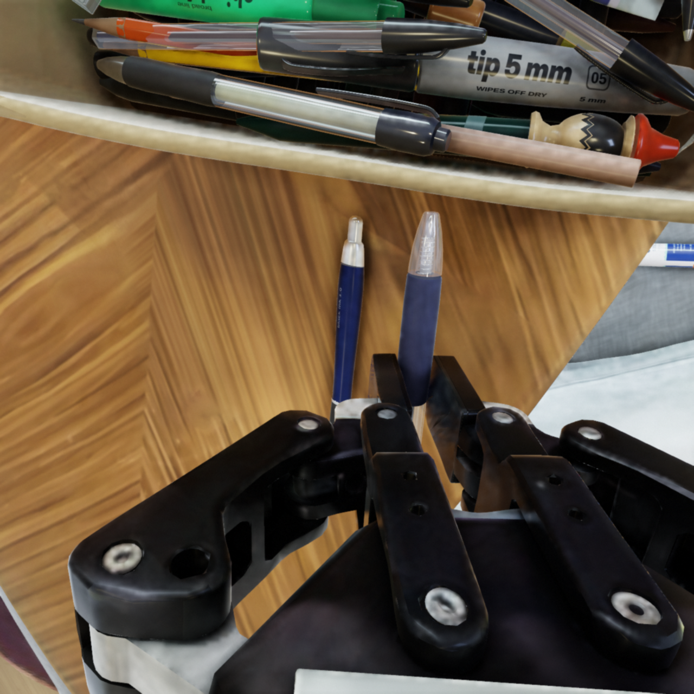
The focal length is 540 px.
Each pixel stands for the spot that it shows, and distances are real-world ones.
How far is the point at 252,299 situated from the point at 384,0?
0.14 m

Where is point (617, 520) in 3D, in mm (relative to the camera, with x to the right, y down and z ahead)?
(61, 39, 122)

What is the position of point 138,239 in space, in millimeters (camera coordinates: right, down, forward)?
(-102, -53, 266)

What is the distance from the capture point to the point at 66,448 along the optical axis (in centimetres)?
31.5

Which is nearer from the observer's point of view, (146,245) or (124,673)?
(124,673)

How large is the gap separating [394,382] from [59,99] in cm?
15.6

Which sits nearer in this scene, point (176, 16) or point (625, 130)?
point (625, 130)

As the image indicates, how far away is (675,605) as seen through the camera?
0.260 ft

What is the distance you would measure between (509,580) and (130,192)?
0.24 m

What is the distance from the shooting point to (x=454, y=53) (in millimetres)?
162

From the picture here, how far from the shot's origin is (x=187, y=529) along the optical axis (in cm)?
8.5

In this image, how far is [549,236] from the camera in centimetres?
23.3

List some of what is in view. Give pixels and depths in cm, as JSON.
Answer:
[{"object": "ballpoint pen", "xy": [350, 295], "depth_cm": 24.4}]

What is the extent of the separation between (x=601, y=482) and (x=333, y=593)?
8.0cm

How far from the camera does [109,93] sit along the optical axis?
0.740ft

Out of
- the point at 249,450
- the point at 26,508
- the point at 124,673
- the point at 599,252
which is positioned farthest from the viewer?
the point at 26,508

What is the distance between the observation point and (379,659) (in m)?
0.07

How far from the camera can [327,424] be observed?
11.8 cm
